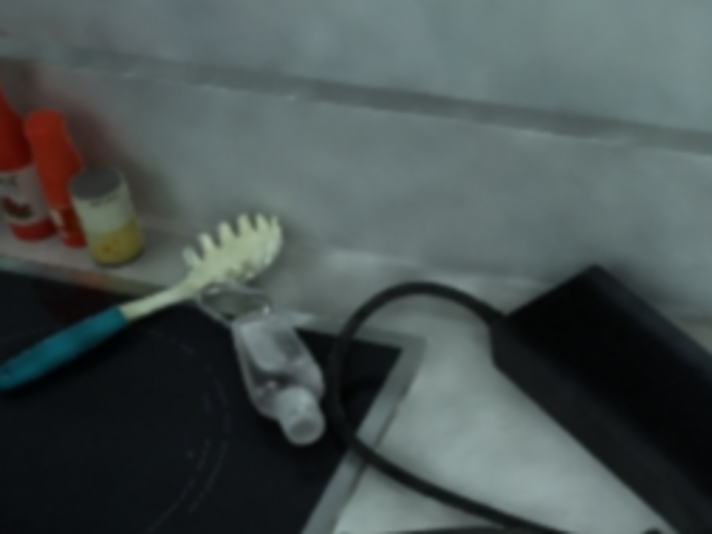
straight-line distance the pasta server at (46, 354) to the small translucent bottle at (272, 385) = 0.13 m.
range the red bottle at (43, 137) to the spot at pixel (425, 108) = 0.21 m.
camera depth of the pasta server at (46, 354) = 0.75 m.
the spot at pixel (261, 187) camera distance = 0.79 m.
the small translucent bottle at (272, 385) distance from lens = 0.69 m.
